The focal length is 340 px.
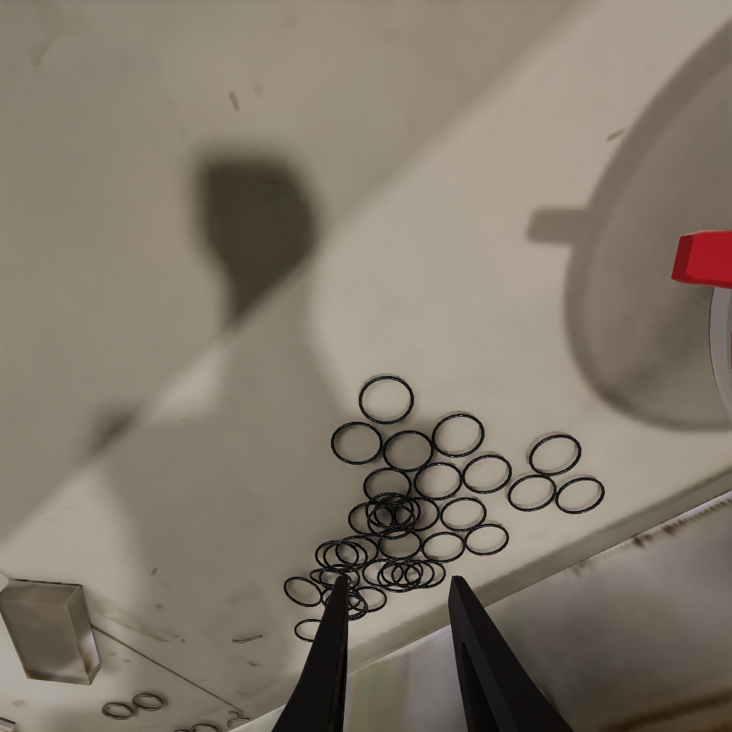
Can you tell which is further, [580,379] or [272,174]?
[580,379]

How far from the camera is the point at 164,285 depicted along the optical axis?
10.1cm

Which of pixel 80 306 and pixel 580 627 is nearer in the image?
pixel 80 306

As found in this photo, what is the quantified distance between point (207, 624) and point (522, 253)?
8.64 inches

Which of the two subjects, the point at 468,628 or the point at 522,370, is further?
the point at 522,370

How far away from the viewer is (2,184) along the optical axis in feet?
0.293

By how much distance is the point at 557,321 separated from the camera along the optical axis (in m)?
0.106

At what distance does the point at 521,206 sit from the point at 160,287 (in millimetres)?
107

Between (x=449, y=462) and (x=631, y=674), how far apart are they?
0.305ft

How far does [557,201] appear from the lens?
92mm

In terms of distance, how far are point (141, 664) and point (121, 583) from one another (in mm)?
70

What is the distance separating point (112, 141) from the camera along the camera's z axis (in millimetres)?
86

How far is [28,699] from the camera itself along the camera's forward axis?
201 millimetres

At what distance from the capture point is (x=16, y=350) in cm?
10.9

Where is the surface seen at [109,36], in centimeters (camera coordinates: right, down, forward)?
(-5.9, -7.6, 7.7)

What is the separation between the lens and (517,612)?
0.154 m

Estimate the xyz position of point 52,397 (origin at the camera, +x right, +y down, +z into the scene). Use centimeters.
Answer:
(-10.9, 1.1, 11.6)
